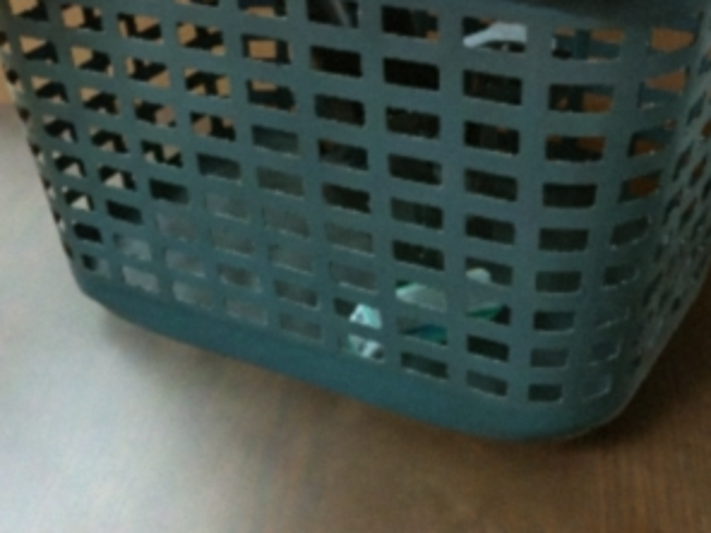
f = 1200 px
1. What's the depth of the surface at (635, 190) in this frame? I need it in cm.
86.2
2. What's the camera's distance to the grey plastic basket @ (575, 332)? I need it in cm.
55.1
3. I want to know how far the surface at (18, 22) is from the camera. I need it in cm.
60.8
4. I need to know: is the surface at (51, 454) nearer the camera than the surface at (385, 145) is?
no
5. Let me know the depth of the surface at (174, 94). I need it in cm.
57.8
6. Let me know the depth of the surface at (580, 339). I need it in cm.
55.4
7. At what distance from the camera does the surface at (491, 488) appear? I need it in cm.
60.0
